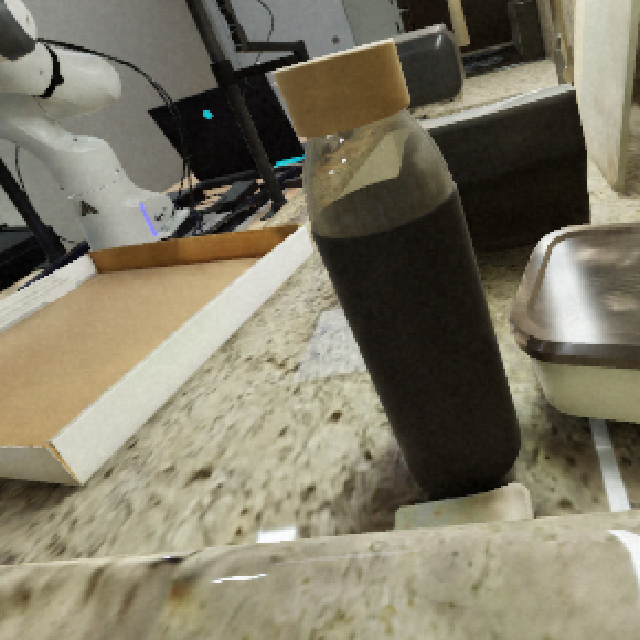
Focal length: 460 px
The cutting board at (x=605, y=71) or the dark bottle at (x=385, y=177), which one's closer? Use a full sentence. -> When the dark bottle at (x=385, y=177) and the cutting board at (x=605, y=71) are compared by distance to the camera, the closer is the dark bottle.
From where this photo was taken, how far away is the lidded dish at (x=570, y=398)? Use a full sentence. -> The lidded dish at (x=570, y=398) sits 24.9 centimetres from the camera.
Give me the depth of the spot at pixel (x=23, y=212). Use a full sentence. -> The camera's distance to the spot at pixel (x=23, y=212) comes out to 134.5 centimetres.
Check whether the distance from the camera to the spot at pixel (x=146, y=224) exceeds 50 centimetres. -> yes
